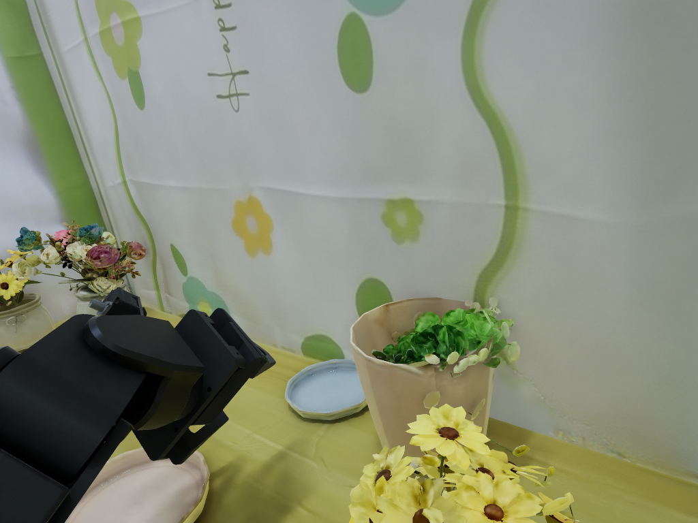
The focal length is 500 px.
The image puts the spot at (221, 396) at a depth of 39 centimetres.
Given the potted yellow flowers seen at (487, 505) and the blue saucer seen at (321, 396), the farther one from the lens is the blue saucer.
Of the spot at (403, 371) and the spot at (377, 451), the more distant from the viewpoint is the spot at (377, 451).
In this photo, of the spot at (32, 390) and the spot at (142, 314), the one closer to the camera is the spot at (32, 390).
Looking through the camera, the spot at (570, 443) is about 46 centimetres away.
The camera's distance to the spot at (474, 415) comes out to 41 centimetres.
